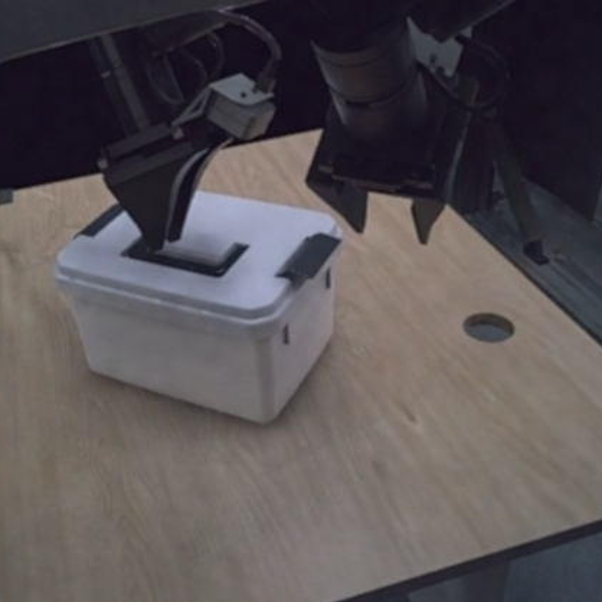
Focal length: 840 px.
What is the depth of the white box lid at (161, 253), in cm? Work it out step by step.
Real size ≈ 24.4 cm
Opposite edges: (73, 237), (317, 282)
Size in pixels = √((317 - 73)² + (282 - 237)²) = 248 px
Depth = focal length × real size / size in pixels = 840 × 24.4 / 248 = 82.6 cm
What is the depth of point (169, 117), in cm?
70.3
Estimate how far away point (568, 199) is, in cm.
220.3
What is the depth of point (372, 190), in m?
0.574
